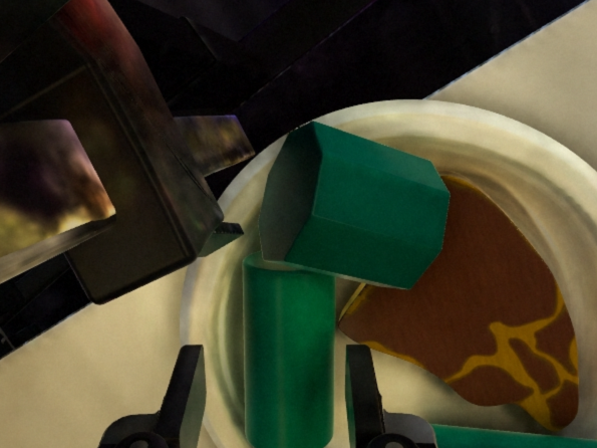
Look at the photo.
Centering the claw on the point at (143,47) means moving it 9.2 centimetres to the left and 7.4 centimetres up.
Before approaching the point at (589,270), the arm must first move 9.9 centimetres to the right and 2.4 centimetres up.
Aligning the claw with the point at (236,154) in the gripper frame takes 1.4 centimetres to the left and 5.7 centimetres up.
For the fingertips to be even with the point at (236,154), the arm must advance 3.8 centimetres.
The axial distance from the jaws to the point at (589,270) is 1.9 centimetres.
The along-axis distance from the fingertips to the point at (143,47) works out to 23.2 centimetres.
